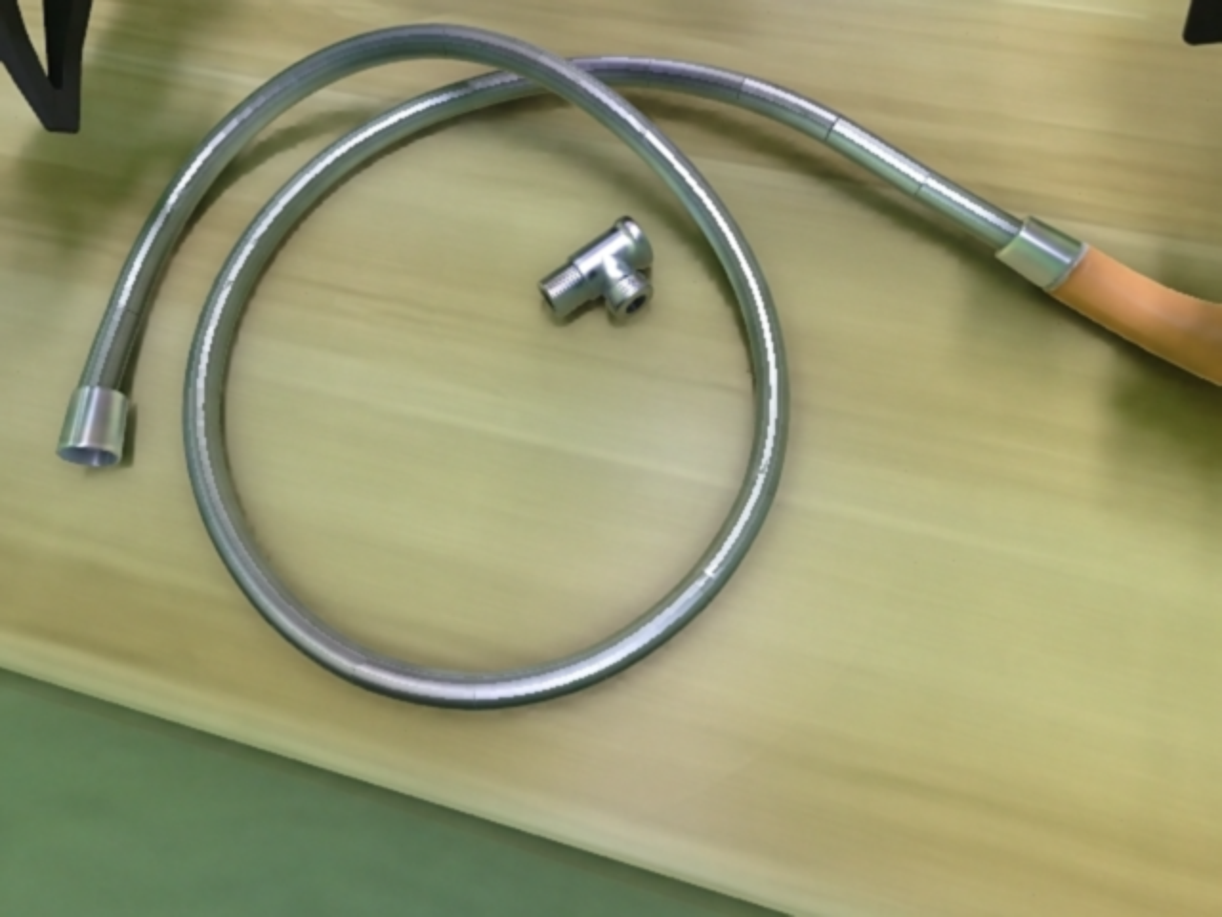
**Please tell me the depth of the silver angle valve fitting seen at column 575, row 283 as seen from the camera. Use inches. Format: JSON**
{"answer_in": 11.6}

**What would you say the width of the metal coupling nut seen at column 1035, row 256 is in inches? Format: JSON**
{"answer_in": 1.0}

